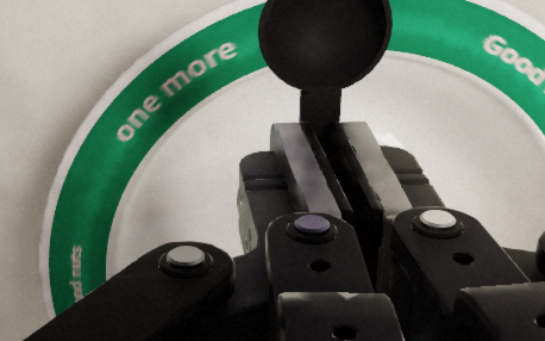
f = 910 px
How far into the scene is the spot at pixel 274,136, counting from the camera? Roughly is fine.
From the lens, the spot at pixel 274,136 is about 16 centimetres away.
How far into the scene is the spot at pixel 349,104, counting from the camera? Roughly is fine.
From the lens, the spot at pixel 349,104 is about 28 centimetres away.
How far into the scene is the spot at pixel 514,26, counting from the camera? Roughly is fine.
From the lens, the spot at pixel 514,26 is about 23 centimetres away.
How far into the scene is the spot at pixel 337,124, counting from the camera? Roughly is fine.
From the lens, the spot at pixel 337,124 is about 16 centimetres away.
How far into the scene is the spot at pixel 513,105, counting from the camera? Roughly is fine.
From the lens, the spot at pixel 513,105 is about 24 centimetres away.
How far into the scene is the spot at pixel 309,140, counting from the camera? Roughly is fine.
From the lens, the spot at pixel 309,140 is about 16 centimetres away.
